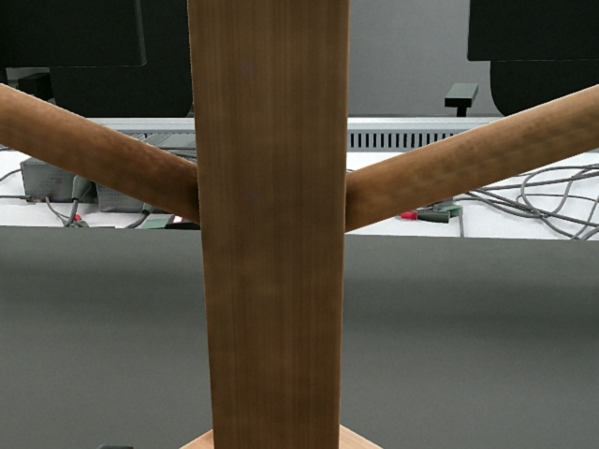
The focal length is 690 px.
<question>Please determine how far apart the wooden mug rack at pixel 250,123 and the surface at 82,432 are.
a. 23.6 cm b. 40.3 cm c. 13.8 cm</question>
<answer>b.</answer>
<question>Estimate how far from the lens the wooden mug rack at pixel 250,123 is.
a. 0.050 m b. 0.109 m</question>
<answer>b.</answer>
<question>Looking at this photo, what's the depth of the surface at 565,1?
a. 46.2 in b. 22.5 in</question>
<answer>a.</answer>
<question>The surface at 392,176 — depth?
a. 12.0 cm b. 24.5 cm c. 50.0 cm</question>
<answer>a.</answer>
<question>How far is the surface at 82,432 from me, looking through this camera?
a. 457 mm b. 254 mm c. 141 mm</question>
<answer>a.</answer>
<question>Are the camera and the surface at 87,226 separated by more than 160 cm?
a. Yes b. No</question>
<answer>b.</answer>
